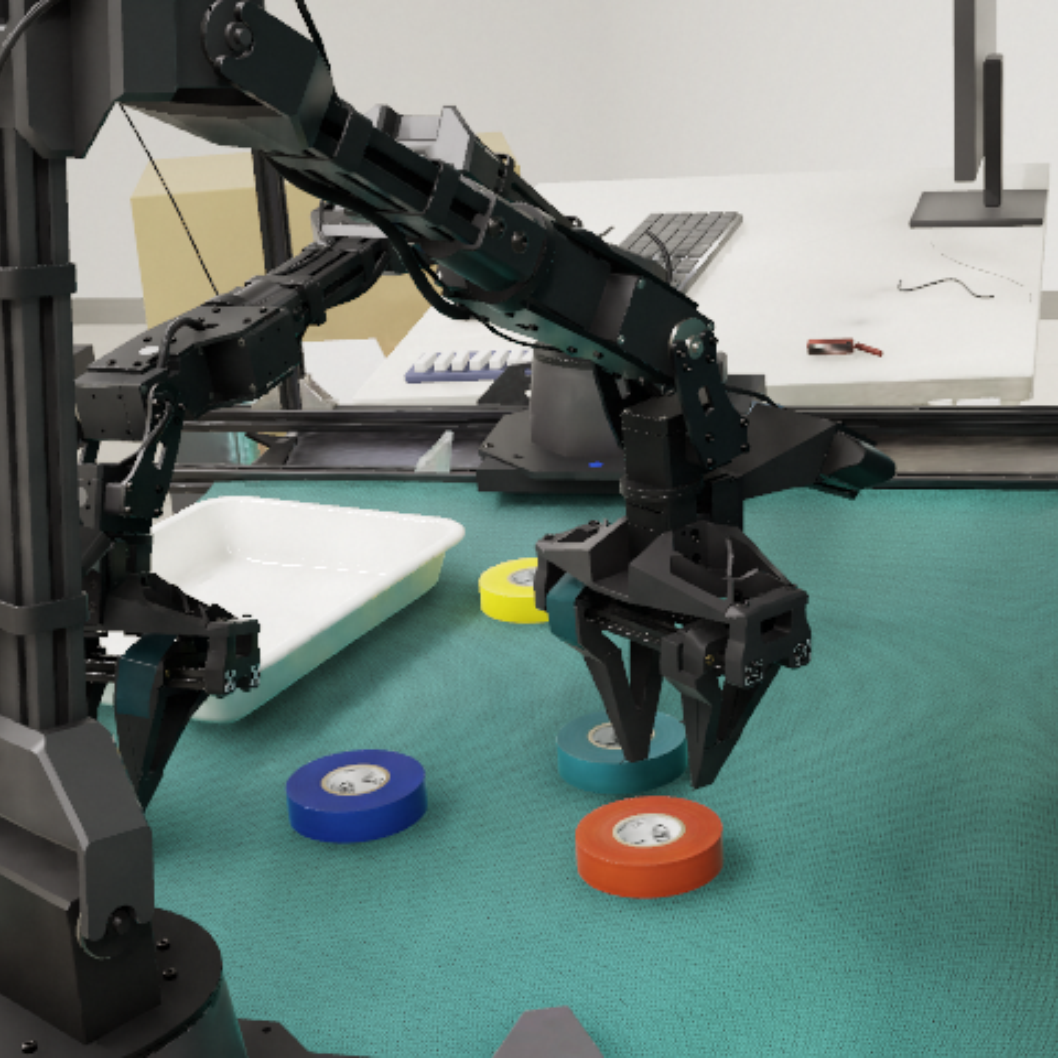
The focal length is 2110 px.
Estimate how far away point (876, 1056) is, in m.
0.90
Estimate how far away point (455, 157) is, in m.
1.31
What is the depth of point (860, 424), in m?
1.74
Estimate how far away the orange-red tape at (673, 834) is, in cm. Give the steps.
Real span ~ 7.3 cm
Edges: (575, 847), (722, 847)
Span in pixels = 722 - 575 = 147 px
Distance = focal length * real span / span in pixels = 2110 * 7.3 / 147 = 104.8 cm
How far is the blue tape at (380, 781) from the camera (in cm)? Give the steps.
Real span ~ 7.4 cm
Edges: (286, 803), (424, 788)
Span in pixels = sqrt((424 - 286)**2 + (803 - 788)**2) = 139 px
Distance = focal length * real span / span in pixels = 2110 * 7.4 / 139 = 112.3 cm
